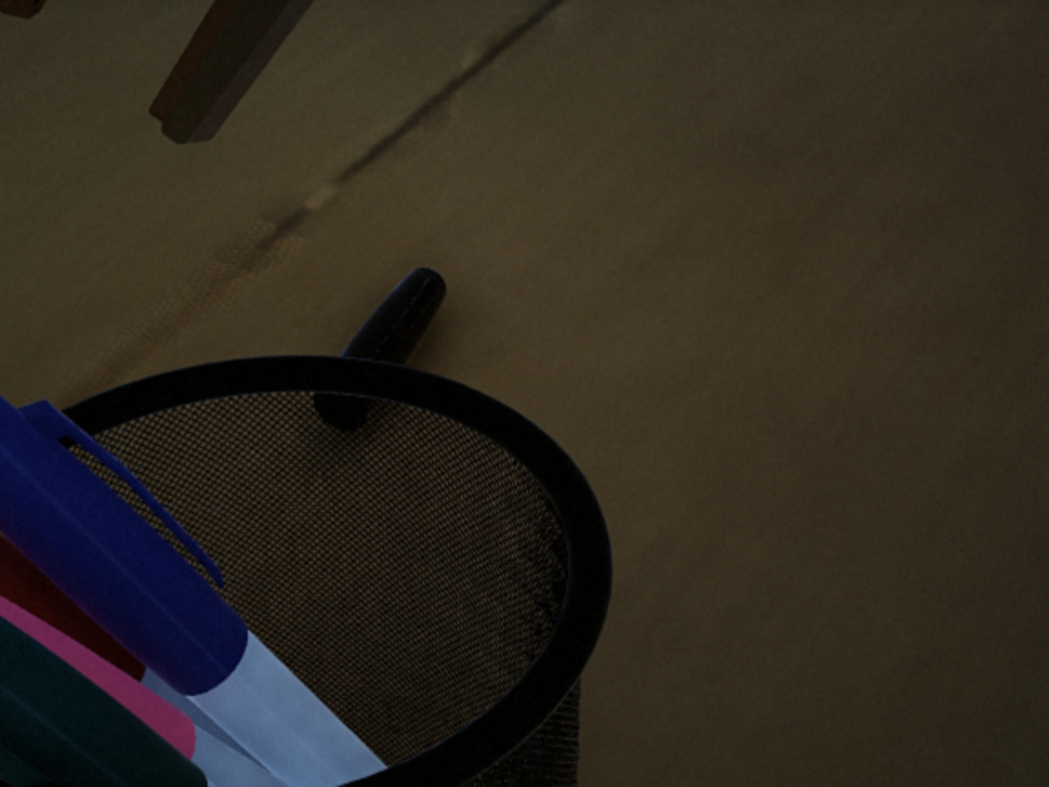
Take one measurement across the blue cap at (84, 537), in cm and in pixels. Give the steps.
Real size ≈ 1.6 cm
Endpoints: (45, 577), (140, 482)
Size in pixels = √((140 − 45)² + (577 − 482)²) = 134 px
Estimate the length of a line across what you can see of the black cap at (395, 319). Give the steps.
Real size ≈ 1.3 cm
Endpoints: (377, 306), (422, 339)
Size in pixels = √((422 − 377)² + (339 − 306)²) = 56 px
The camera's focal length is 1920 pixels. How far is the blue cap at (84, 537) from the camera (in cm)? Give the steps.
Distance from the camera = focal length × real size / size in pixels = 1920 × 1.6 / 134 = 22.9 cm
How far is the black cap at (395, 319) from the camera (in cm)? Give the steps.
Distance from the camera = focal length × real size / size in pixels = 1920 × 1.3 / 56 = 44.6 cm
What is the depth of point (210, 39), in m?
0.270
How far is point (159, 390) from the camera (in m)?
0.274
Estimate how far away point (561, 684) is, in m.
0.221
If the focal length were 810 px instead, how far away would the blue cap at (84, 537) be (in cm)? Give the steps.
Distance from the camera = focal length × real size / size in pixels = 810 × 1.6 / 134 = 9.7 cm
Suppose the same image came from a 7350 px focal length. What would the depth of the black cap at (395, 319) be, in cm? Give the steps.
Distance from the camera = focal length × real size / size in pixels = 7350 × 1.3 / 56 = 170.6 cm
